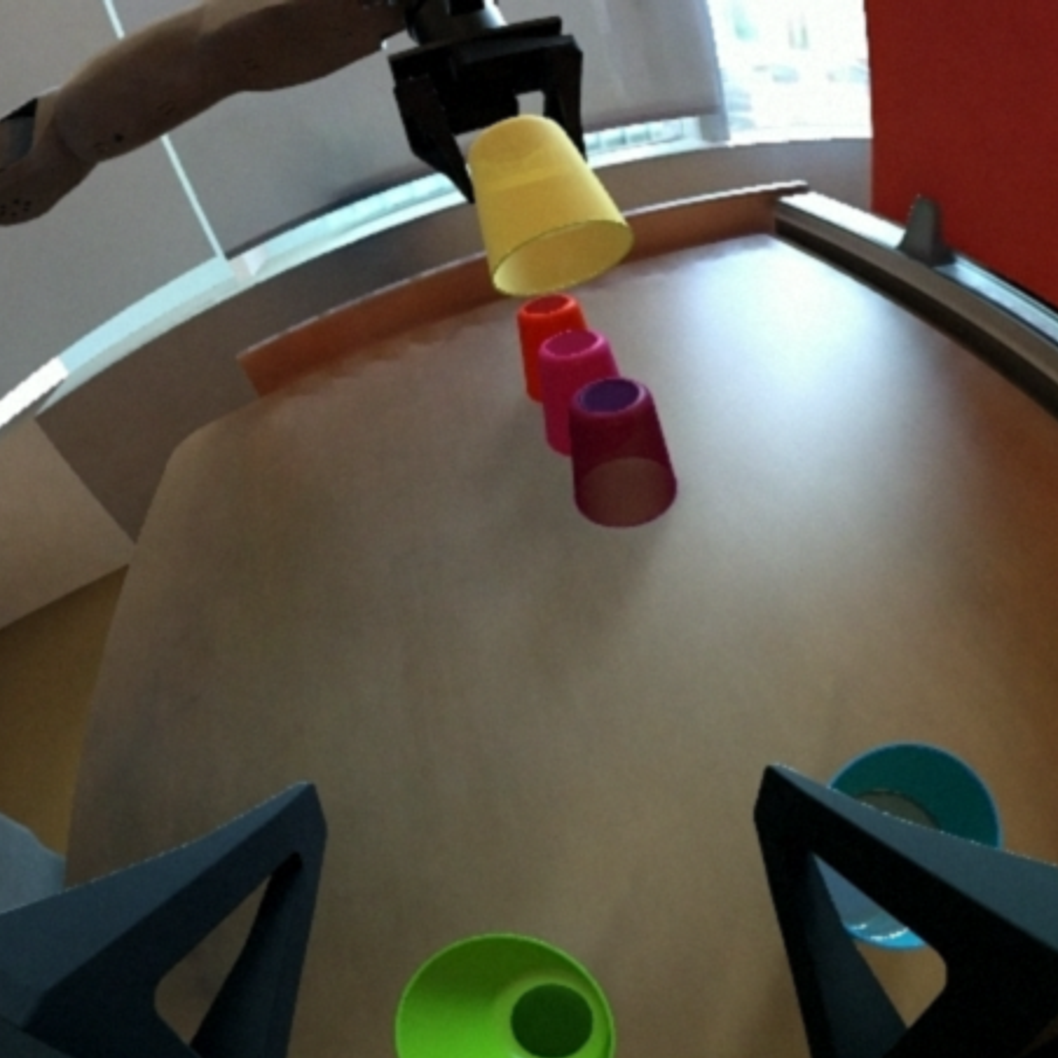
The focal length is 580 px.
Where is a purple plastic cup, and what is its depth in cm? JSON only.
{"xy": [628, 434], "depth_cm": 34.9}
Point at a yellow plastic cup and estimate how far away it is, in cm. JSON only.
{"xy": [553, 237], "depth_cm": 29.8}
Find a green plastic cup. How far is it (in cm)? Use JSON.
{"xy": [457, 1045], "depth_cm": 17.9}
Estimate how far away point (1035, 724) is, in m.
0.23
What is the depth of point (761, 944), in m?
0.21
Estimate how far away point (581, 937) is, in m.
0.23
